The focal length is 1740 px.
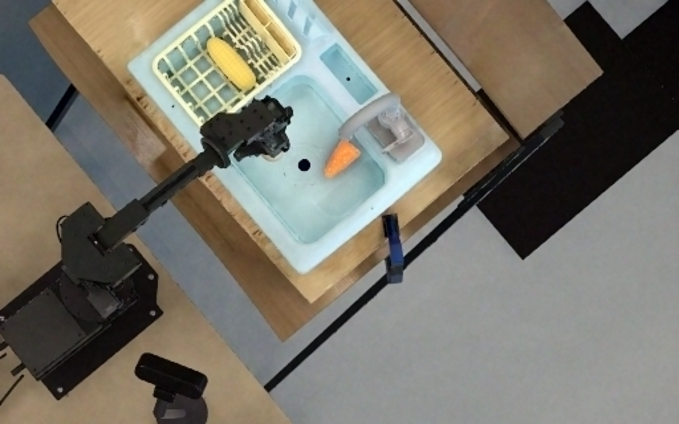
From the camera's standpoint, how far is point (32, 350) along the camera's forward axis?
245.5 centimetres

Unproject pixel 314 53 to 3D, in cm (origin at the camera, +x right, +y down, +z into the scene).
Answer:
(-3.5, -22.4, 245.5)

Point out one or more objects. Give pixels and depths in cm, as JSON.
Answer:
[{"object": "yellow corn", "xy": [236, 73], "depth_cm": 246.5}, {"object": "yellow dish rack", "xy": [281, 36], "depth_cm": 246.0}, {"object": "grey toy faucet", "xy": [390, 110], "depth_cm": 233.3}, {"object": "orange toy carrot", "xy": [346, 155], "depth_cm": 246.8}]

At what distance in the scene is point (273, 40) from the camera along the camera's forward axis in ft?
8.04

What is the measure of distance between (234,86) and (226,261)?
0.830ft

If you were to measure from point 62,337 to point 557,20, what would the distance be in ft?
2.73

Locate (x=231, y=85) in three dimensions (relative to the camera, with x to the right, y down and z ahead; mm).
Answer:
(-155, -182, 2495)

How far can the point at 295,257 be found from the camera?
2423 mm

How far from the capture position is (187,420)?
253.6 centimetres

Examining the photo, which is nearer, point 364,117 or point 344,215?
point 364,117

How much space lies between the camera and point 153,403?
8.362 feet

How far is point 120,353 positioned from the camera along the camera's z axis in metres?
2.56

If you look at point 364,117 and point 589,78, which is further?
point 589,78

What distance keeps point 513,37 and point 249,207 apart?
444 millimetres

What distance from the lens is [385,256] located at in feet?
8.27

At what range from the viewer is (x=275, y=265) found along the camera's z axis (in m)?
2.52

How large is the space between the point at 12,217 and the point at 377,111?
25.03 inches

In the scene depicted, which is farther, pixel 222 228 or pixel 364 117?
pixel 222 228
